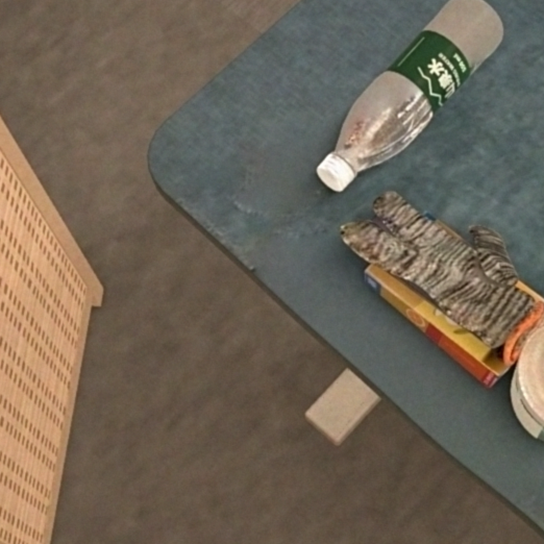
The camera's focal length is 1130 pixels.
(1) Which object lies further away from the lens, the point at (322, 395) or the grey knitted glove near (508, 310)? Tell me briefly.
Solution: The point at (322, 395), it's more distant.
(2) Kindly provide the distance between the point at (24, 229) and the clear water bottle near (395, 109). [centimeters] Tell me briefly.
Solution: Estimated: 64.6 cm.
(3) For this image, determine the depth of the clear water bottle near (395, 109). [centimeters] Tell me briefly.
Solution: 104.1 cm or so.
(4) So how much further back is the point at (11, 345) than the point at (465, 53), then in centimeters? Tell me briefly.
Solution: Approximately 41.2 cm.
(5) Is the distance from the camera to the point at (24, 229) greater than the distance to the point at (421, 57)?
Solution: yes
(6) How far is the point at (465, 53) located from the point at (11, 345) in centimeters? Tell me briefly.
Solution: The distance is about 73.2 cm.
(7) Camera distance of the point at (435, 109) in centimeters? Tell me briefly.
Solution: It's 106.8 cm away.
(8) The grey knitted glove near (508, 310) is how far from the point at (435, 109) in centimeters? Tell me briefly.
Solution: Around 22.4 cm.
